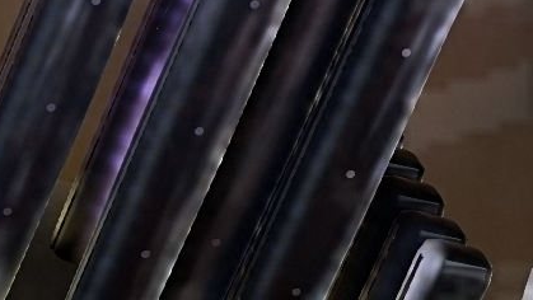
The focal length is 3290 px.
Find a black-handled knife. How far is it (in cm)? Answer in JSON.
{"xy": [227, 70], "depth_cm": 68.7}
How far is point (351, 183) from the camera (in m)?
0.706
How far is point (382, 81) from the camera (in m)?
0.697
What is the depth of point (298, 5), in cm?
70.3
